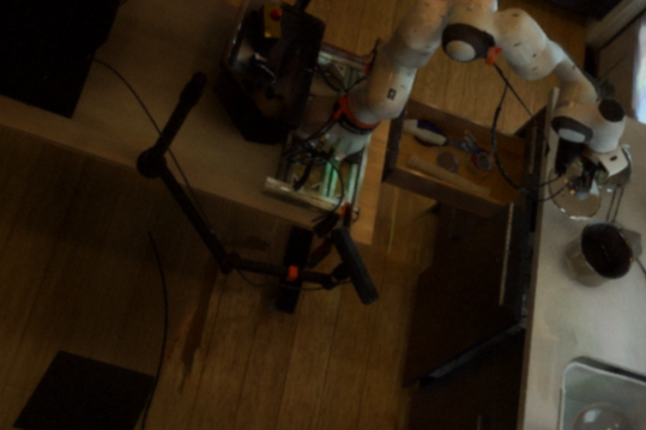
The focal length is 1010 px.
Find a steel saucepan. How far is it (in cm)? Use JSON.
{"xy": [605, 258], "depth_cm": 289.4}
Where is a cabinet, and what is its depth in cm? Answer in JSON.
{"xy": [439, 429], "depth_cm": 307.9}
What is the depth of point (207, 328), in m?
3.276
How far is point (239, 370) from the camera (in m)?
3.262
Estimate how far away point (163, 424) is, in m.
3.092
